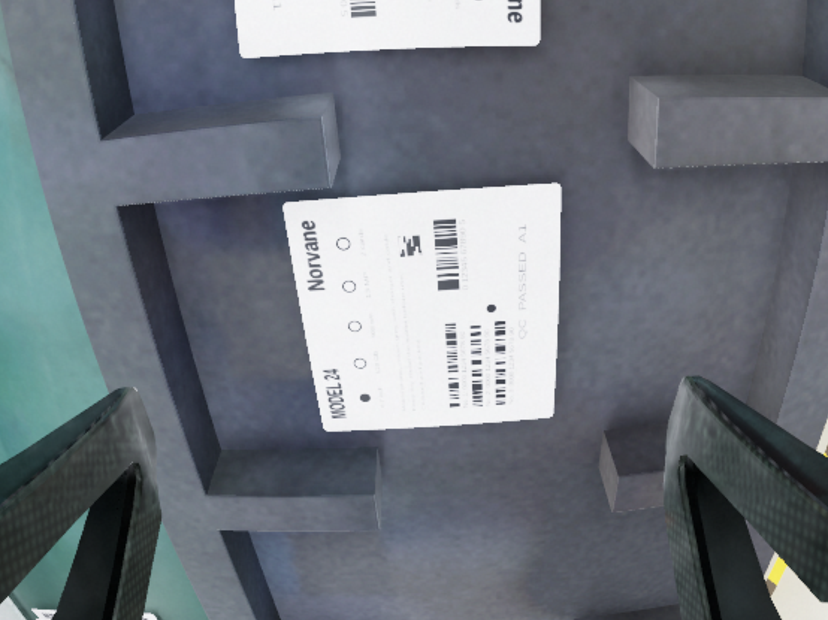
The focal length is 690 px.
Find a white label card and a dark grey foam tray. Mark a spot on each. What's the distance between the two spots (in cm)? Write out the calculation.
White label card: pixel (389, 312), depth ≈ 19.0 cm
Dark grey foam tray: pixel (495, 549), depth ≈ 23.9 cm
Offset across the image ≈ 10.3 cm
Depth offset = 23.9 − 19.0 = 4.9 cm
Total distance = √(offset across the image² + depth offset²) = √(10.3² + 4.9²) = 11.4 cm
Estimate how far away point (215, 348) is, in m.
0.20
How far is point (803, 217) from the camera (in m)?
0.17
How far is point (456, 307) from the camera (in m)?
0.19
